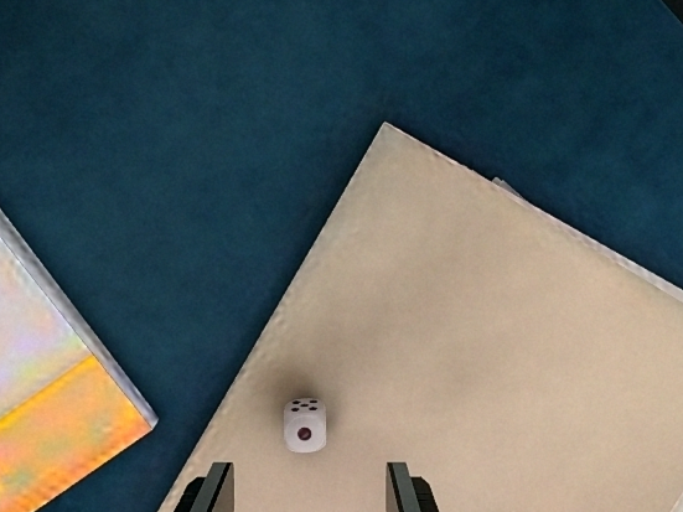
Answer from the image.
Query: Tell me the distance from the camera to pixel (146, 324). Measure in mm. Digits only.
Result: 249
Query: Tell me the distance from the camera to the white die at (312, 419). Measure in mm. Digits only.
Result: 230
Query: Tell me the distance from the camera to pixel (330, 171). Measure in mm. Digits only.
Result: 242
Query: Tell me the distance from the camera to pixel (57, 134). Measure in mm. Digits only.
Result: 237
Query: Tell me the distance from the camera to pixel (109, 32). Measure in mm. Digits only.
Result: 232
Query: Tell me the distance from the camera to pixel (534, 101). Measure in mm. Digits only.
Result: 240
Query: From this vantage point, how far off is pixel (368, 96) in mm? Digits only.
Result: 238
